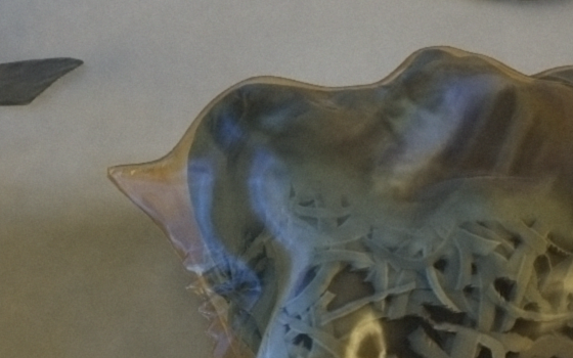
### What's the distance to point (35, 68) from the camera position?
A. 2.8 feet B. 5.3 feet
B. 5.3 feet

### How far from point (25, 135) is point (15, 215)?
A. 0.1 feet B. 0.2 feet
B. 0.2 feet

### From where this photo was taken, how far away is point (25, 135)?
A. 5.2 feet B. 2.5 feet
A. 5.2 feet

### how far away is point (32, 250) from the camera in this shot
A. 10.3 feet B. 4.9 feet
B. 4.9 feet

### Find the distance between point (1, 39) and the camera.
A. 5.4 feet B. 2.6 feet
A. 5.4 feet

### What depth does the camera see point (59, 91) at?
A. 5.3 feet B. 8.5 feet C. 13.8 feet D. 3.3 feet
A. 5.3 feet

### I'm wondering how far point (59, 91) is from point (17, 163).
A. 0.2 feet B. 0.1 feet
A. 0.2 feet

